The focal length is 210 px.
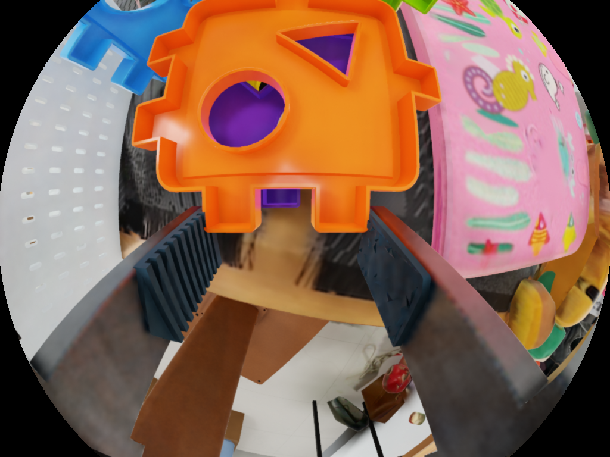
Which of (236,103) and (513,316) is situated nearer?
(236,103)

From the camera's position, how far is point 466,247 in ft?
0.337

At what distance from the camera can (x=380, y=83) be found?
0.069 metres

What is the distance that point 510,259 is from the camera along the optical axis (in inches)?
3.79

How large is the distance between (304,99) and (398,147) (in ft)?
0.137

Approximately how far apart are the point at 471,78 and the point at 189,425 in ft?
1.627

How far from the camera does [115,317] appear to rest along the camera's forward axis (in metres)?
0.025

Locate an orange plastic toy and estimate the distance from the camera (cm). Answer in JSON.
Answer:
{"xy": [202, 58], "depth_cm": 6.3}

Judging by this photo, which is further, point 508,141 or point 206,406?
point 206,406

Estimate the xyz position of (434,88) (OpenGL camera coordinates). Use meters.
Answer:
(0.053, 0.057, -0.062)

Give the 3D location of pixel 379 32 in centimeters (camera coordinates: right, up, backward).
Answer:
(3.5, 9.2, -6.4)

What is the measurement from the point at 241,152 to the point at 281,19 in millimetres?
68

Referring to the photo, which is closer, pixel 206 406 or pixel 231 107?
pixel 231 107

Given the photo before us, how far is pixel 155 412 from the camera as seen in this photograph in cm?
16.6

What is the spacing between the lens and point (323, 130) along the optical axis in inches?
2.83

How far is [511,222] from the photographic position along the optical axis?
0.304 ft

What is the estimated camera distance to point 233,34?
0.202 feet

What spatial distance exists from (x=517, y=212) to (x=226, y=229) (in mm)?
170
